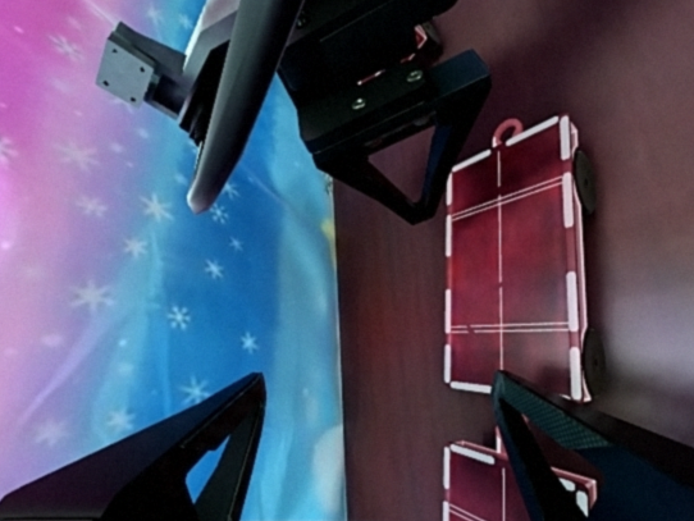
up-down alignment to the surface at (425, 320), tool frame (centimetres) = down 4.2
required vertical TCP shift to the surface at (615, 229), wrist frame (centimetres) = up 5.1
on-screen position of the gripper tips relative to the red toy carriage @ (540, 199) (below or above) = below
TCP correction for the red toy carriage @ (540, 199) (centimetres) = right 8.9 / up 6.8
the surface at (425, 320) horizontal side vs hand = right
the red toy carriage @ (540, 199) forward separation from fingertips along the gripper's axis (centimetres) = 7.3
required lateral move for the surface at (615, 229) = right
